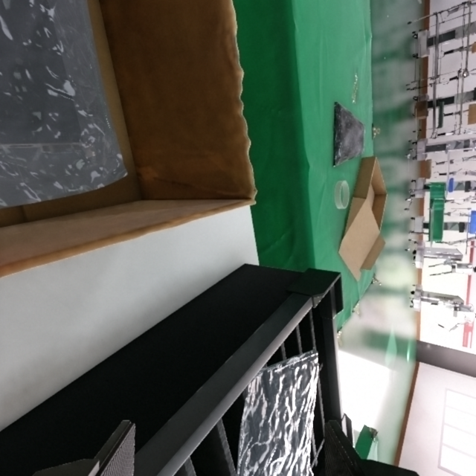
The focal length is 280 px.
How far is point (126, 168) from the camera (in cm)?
29.2
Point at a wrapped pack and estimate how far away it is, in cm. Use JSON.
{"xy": [342, 143], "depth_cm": 83.3}
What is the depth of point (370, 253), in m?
1.081
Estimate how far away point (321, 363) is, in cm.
43.3
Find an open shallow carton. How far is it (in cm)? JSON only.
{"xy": [358, 227], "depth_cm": 95.9}
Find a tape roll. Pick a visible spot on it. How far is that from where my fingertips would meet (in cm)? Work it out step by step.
Where the fingertips would meet: pixel (230, 435), depth ~ 11.5 cm
Tape roll: pixel (336, 190), depth ~ 83.3 cm
Forward = object depth - fingertip depth = 83.3 - 11.5 = 71.8 cm
Right of the fingertips ~ 30.0 cm
Down from the fingertips ~ -22.4 cm
Total distance = sqrt(forward**2 + right**2 + down**2) = sqrt(71.8**2 + 30.0**2 + (-22.4)**2) = 81.0 cm
